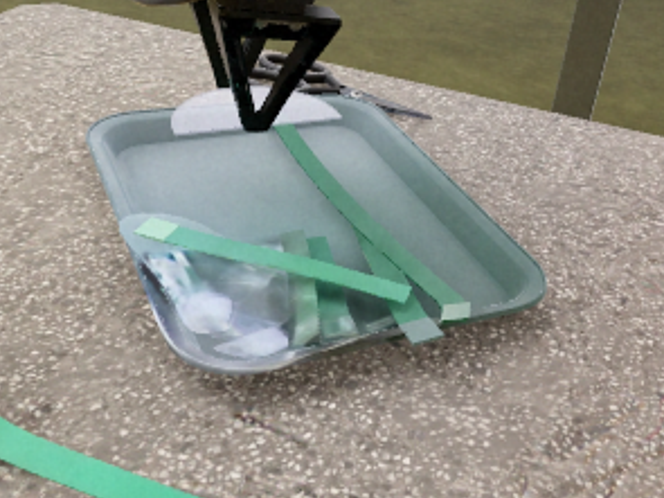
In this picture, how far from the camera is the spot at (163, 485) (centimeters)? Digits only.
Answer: 33.6
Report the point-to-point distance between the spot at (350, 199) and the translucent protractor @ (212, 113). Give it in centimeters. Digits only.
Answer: 10.2
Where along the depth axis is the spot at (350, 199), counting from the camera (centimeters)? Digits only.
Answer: 53.3
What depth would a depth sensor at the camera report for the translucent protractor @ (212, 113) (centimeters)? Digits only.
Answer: 49.3
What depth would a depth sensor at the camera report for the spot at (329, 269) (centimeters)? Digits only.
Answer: 43.5
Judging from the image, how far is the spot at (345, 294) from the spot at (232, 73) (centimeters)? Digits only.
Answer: 13.3
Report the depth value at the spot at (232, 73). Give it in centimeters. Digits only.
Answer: 45.1
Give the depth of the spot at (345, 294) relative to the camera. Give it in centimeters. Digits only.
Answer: 45.3
